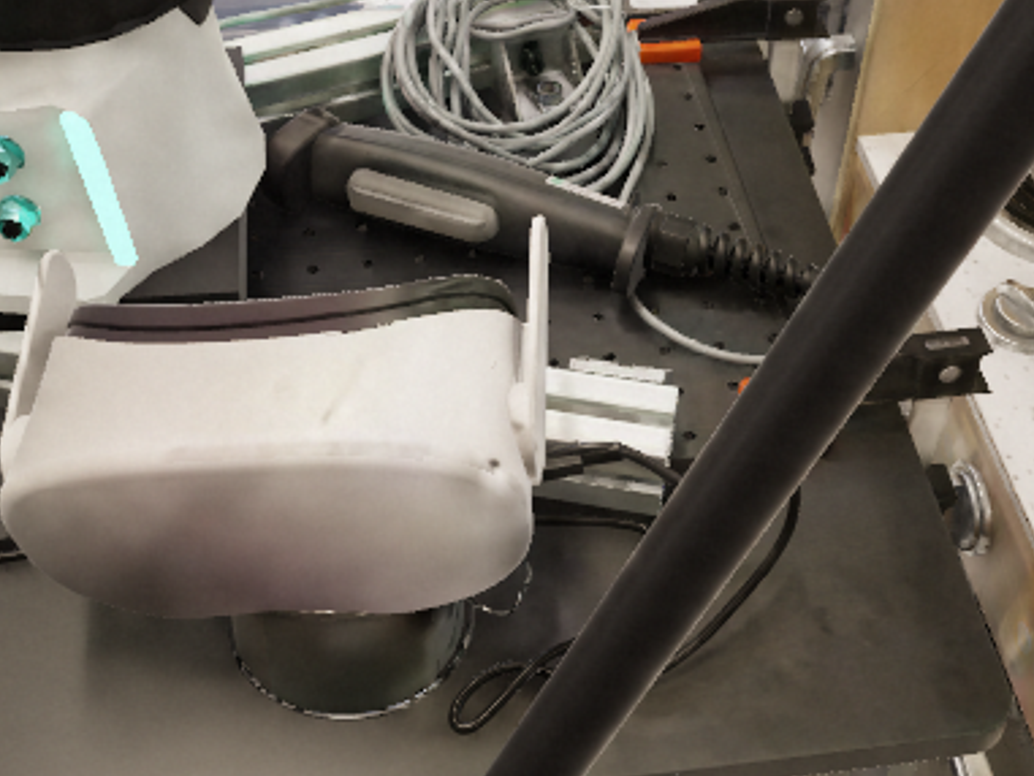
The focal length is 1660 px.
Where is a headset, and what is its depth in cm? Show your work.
Pixel: (137, 514)
Edges: (0, 446), (544, 410)
Apparent size = sqrt((544 - 0)**2 + (446 - 410)**2) = 545 px
Actual size ~ 18.9 cm
Depth = focal length * actual size / apparent size = 1660 * 18.9 / 545 = 57.6 cm
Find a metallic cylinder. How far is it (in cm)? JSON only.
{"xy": [335, 685], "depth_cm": 61.5}
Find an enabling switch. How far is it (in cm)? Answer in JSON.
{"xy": [392, 188], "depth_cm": 75.6}
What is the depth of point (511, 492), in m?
0.534
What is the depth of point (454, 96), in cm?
80.4
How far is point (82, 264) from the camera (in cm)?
68.1
